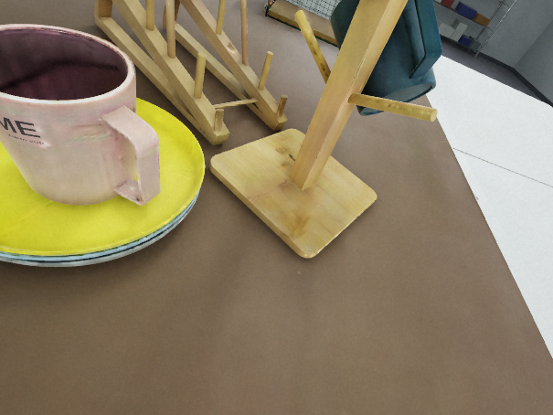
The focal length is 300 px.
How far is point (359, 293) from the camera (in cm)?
29.4
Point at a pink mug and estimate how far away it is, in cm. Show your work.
Location: (16, 73)
Edges: (63, 27), (63, 203)
Apparent span = 203 - 27 = 176 px
Real span ≈ 12.1 cm
Depth = focal length × real span / apparent span = 300 × 12.1 / 176 = 20.6 cm
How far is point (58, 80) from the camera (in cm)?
21.9
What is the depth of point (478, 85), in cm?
110.3
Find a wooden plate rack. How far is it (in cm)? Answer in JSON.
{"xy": [213, 128], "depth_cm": 34.4}
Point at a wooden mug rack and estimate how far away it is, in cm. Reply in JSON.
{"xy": [319, 199], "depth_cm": 34.8}
